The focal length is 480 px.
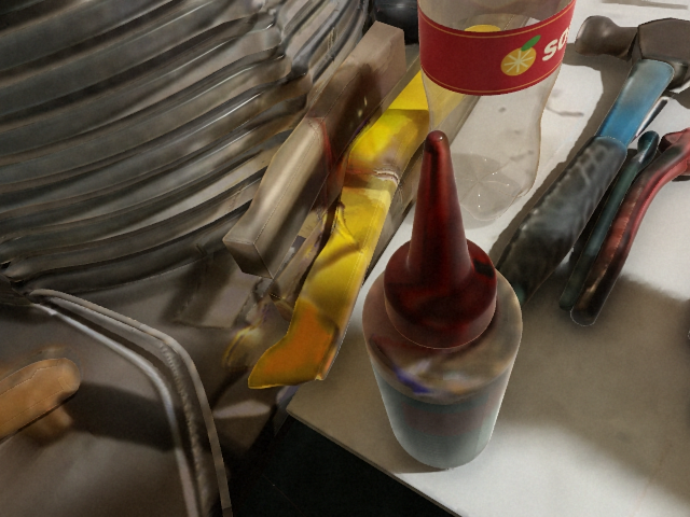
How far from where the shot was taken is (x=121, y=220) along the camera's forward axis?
257 mm

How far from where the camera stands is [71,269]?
0.284 meters

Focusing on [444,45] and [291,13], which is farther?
[291,13]

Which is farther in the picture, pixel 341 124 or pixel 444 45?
pixel 341 124

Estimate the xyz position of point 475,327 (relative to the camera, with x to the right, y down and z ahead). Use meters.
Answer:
(0.030, 0.016, 0.110)

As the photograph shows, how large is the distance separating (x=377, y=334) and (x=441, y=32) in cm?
12.0

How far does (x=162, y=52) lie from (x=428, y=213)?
0.169 m

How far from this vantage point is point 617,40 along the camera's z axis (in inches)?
11.80

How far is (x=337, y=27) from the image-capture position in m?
0.275

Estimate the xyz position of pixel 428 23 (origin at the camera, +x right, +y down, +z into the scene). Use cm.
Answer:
(3.2, -8.9, 18.2)

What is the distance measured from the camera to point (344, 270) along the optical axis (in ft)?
0.721

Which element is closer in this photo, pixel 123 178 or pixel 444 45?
pixel 444 45

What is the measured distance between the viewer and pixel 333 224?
0.785 ft

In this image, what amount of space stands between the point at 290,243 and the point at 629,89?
0.209 metres

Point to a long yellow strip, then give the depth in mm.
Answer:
(335, 283), 217 mm

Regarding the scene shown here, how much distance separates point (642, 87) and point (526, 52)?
137 millimetres

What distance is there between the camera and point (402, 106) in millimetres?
278

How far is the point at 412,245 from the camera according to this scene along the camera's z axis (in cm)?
10.1
